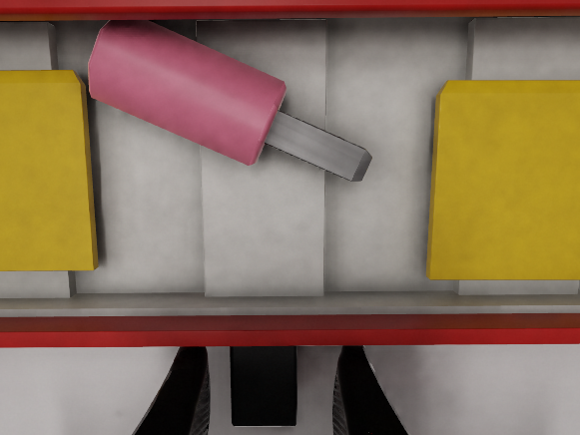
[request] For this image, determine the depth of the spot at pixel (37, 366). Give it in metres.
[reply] 0.137
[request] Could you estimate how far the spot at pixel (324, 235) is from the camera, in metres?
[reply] 0.127
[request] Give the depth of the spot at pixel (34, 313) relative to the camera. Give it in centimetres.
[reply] 11.4
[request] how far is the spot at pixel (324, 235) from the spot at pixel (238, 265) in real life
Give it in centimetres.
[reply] 2.5
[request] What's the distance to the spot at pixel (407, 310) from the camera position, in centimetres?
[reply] 11.7
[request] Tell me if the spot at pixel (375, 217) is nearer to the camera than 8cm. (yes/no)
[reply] No
